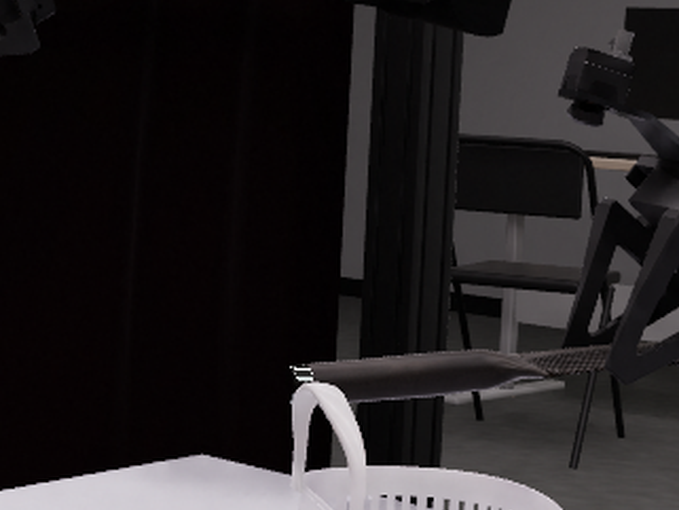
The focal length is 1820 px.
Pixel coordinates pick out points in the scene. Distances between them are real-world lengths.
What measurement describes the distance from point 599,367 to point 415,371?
8.6cm

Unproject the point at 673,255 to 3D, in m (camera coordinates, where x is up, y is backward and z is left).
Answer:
(0.000, -0.816, -0.151)

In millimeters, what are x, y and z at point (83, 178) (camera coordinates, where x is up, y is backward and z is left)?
(86, -2103, 291)

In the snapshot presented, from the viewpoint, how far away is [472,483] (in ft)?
2.53

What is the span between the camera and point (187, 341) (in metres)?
2.23

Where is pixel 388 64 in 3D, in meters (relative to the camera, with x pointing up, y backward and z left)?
(0.231, -2.221, -0.059)

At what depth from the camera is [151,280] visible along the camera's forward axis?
221.0 centimetres

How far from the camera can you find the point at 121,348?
2.15m

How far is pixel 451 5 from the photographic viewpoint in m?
1.25

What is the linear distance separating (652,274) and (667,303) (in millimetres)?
84

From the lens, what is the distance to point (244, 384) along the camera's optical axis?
7.661 ft

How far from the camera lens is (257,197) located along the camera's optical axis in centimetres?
233.3

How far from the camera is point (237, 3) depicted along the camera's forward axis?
2.23 meters

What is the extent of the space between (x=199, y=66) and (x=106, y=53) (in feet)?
0.48

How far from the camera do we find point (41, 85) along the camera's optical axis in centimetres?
207.5
